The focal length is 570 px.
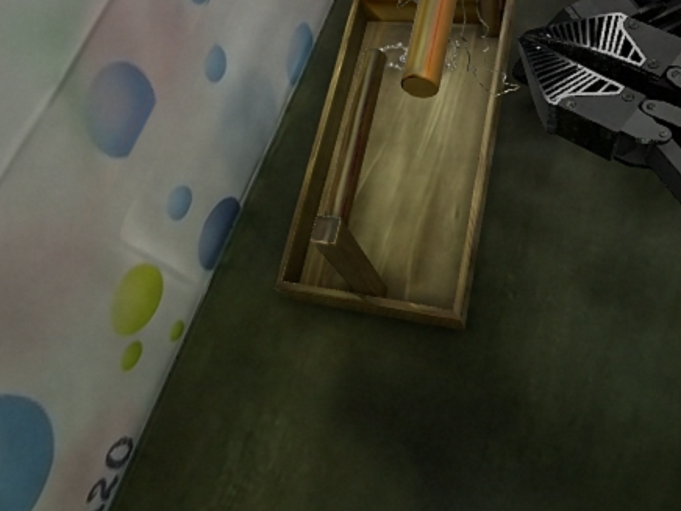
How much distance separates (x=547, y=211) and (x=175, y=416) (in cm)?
35.4

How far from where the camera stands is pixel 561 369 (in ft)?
1.39

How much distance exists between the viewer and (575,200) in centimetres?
45.9

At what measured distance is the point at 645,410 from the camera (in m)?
0.40

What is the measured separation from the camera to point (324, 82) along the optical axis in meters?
0.56

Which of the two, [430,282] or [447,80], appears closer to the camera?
[430,282]

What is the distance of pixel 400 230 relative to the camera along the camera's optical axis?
1.597ft

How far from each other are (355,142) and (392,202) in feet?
0.48

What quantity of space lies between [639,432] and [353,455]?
0.21 meters

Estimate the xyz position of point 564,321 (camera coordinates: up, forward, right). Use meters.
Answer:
(-0.050, 0.433, 0.172)

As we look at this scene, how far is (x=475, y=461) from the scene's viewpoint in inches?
16.55

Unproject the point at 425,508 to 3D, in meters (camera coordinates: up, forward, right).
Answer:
(-0.182, 0.420, 0.062)

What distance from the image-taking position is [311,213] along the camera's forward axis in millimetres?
500

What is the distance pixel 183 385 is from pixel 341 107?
0.28 m

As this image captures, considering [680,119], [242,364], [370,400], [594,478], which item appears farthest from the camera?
[242,364]

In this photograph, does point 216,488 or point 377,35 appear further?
point 377,35

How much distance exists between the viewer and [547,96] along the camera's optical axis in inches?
10.70
